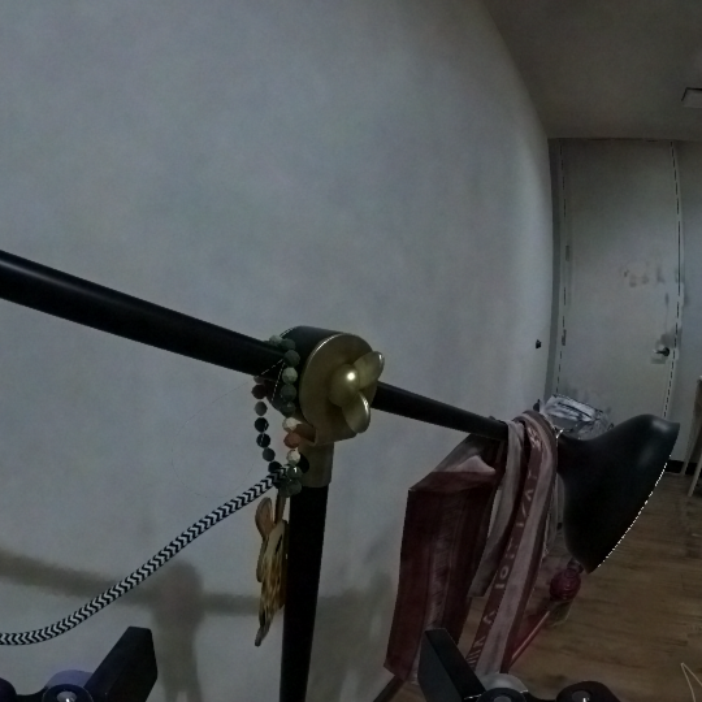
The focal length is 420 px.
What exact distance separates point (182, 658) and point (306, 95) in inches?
27.20

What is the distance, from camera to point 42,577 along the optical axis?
0.242 metres

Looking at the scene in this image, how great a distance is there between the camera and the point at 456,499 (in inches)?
14.57

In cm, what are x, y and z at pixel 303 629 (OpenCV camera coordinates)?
(-2.3, 16.3, 21.0)

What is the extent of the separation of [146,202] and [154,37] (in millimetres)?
160

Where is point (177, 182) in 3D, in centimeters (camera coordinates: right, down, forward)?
(-14.8, -14.7, 32.6)

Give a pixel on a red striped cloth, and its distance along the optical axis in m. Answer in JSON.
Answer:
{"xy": [518, 542], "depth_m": 0.327}

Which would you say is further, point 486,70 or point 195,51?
point 486,70

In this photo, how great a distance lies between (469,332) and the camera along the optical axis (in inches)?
42.56

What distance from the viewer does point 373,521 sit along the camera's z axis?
2.389 feet

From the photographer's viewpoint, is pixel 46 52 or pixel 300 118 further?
pixel 300 118

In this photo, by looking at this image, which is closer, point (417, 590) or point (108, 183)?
point (108, 183)

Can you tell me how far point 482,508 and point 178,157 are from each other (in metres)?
0.412

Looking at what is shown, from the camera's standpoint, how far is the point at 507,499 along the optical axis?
13.15 inches

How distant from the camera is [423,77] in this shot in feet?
2.438

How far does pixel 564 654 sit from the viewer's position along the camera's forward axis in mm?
1163

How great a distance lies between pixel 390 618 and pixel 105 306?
1056mm

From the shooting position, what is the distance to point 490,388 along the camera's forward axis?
1.367 m
